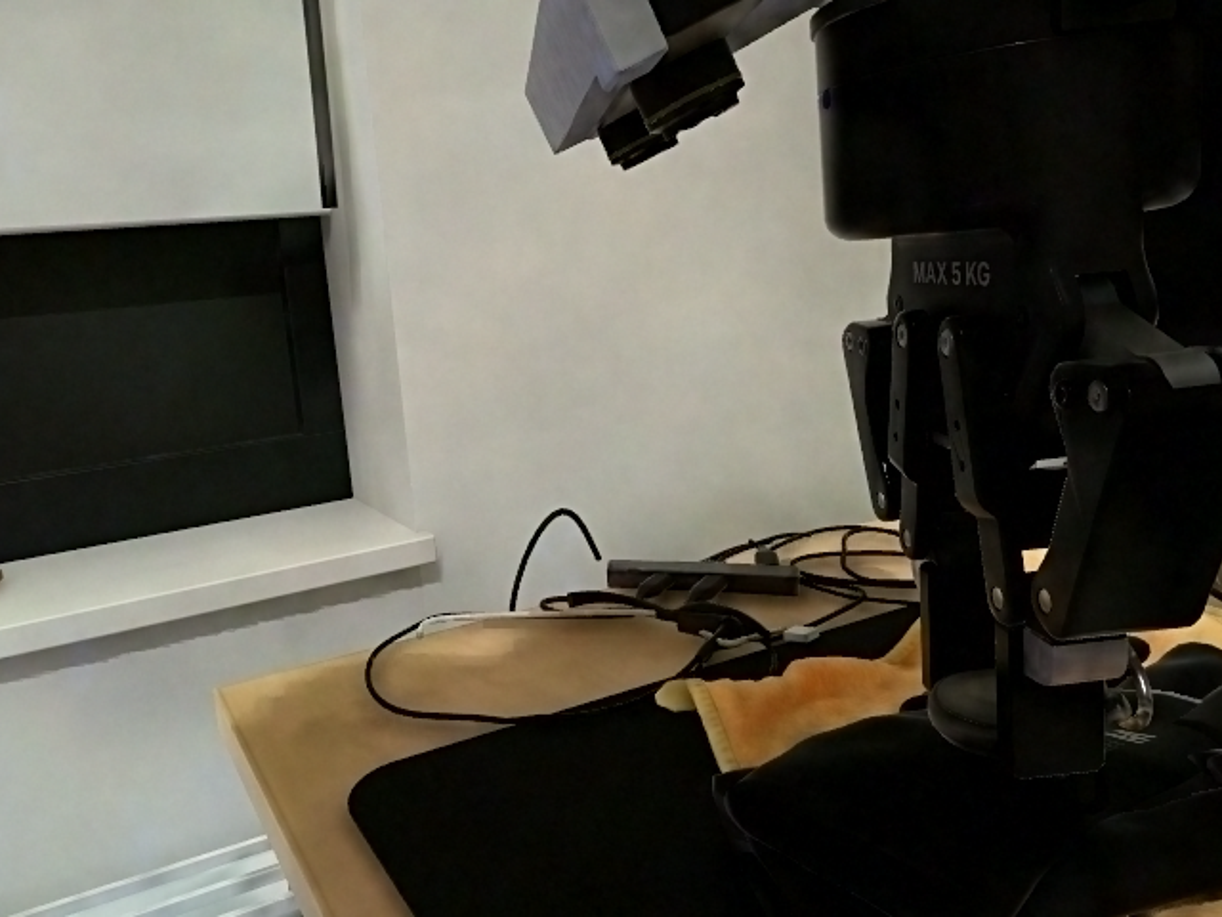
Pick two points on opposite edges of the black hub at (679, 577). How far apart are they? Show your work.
Physical span ≈ 11.4 cm
Edges: (607, 584), (797, 568)
Span in pixels = sqrt((797 - 607)^2 + (584 - 568)^2) = 191 px
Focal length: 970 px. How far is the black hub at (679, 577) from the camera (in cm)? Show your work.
Distance from the camera = focal length * physical span / span in pixels = 970 * 11.4 / 191 = 57.9 cm
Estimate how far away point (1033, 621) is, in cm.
21.1
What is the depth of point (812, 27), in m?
0.219
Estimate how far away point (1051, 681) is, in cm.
20.8
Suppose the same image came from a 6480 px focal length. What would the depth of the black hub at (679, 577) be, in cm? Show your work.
Distance from the camera = focal length * physical span / span in pixels = 6480 * 11.4 / 191 = 386.8 cm
